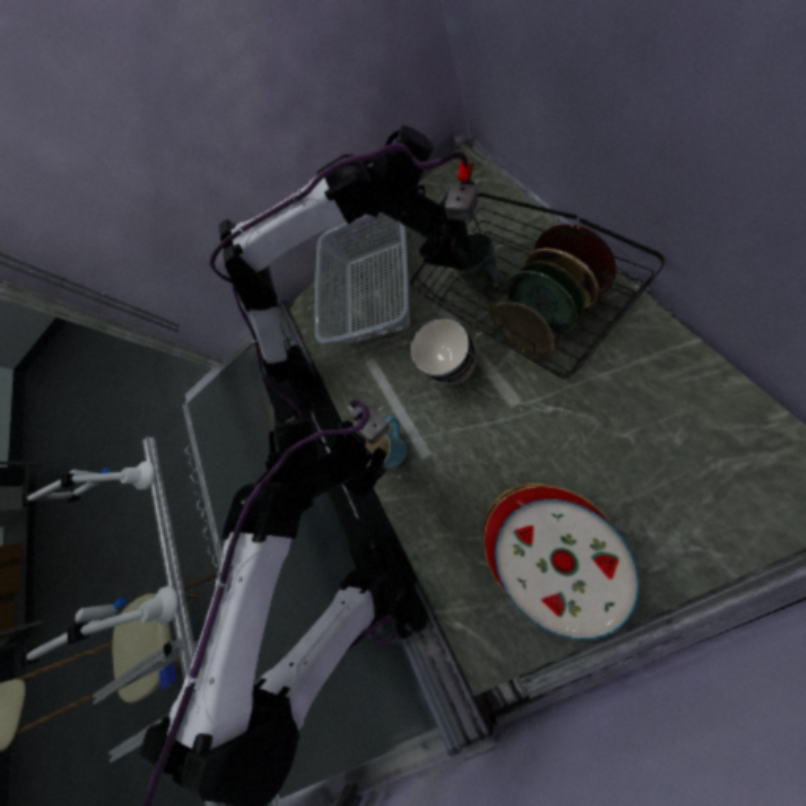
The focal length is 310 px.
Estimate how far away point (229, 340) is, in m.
1.066
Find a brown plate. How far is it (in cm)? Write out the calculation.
Pixel: (523, 315)
Edge pixels: (489, 310), (553, 342)
Span in the image = √((553 − 489)² + (342 − 310)²) = 72 px
Real span ≈ 14.3 cm
Depth = focal length × real span ÷ span in the image = 310 × 14.3 ÷ 72 = 61.6 cm
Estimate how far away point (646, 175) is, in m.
0.469
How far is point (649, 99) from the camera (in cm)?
39.8
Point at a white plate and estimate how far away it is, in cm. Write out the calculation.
Pixel: (589, 572)
Edge pixels: (523, 613), (611, 525)
Span in the image = √((611 − 523)² + (613 − 525)²) = 124 px
Real span ≈ 20.6 cm
Depth = focal length × real span ÷ span in the image = 310 × 20.6 ÷ 124 = 51.5 cm
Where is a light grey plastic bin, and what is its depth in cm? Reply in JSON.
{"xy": [334, 249], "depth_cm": 90.2}
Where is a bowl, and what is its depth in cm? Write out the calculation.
Pixel: (439, 340)
Edge pixels: (411, 347), (468, 347)
Span in the image = 468 − 411 = 57 px
Real span ≈ 12.0 cm
Depth = focal length × real span ÷ span in the image = 310 × 12.0 ÷ 57 = 65.3 cm
